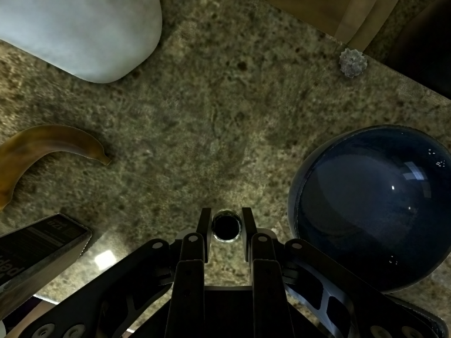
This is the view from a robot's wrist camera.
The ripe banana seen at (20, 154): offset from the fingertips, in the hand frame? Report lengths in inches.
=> 9.2 inches left; 1.6 inches up; 2.8 inches forward.
